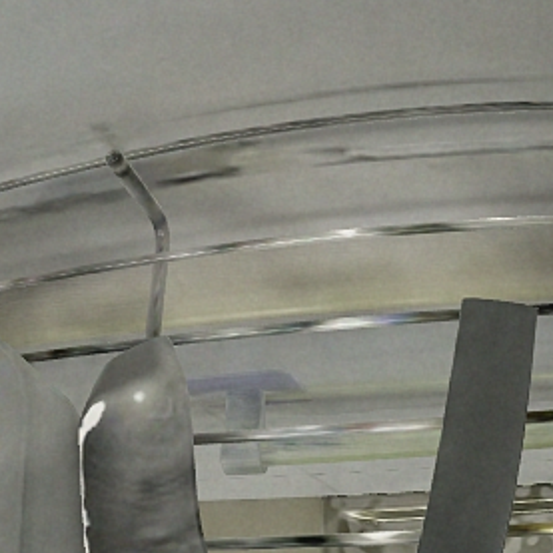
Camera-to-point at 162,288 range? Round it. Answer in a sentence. I'd say 18 centimeters.
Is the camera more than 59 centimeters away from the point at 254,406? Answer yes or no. no
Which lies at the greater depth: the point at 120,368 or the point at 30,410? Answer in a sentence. My answer is the point at 120,368.
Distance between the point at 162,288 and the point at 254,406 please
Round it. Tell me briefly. roughly 15 centimeters
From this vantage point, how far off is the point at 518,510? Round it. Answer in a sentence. Its depth is about 72 centimeters.
